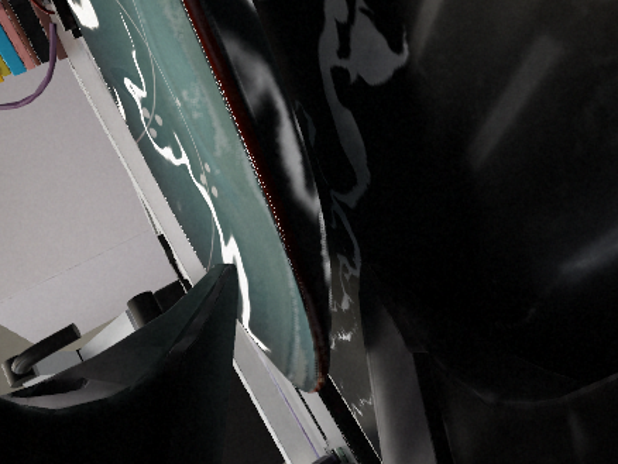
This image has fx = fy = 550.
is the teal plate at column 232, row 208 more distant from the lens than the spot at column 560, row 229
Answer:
yes
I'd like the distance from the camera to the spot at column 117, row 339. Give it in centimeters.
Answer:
102.1 centimeters
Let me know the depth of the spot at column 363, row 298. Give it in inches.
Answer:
5.6 inches
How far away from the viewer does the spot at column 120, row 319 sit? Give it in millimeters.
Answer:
1020 millimeters
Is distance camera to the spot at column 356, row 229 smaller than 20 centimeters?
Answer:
yes
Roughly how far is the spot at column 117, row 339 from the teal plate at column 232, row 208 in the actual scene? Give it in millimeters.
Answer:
879 millimeters
